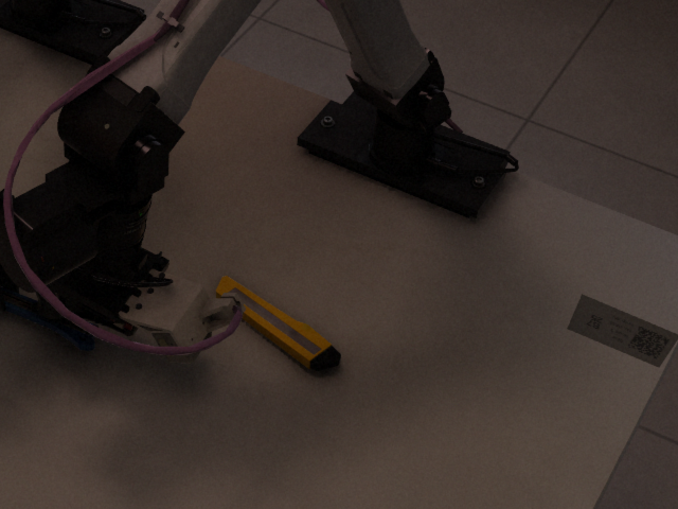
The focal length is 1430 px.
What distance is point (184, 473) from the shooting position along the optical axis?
1.208m

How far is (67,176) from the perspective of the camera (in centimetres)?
110.9

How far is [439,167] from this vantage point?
145.8cm

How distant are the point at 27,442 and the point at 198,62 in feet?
1.210

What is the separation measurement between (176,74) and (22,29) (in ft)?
1.904

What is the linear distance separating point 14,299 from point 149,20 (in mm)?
346

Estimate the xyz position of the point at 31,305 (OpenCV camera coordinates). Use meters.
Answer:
(-0.281, 0.047, 1.299)

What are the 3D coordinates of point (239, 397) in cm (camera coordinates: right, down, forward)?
(-8.8, 12.7, 127.0)

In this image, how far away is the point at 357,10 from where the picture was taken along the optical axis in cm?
122.7

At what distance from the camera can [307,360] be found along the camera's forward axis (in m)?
1.281

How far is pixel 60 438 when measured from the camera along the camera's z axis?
1.225 meters

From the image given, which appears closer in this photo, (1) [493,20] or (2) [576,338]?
(2) [576,338]

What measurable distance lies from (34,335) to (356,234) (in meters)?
0.334

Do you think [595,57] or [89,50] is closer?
[89,50]

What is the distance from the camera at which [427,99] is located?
1368 millimetres

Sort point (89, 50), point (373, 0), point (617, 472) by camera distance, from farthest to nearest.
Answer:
point (617, 472), point (89, 50), point (373, 0)

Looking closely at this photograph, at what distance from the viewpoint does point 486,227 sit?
1446 millimetres
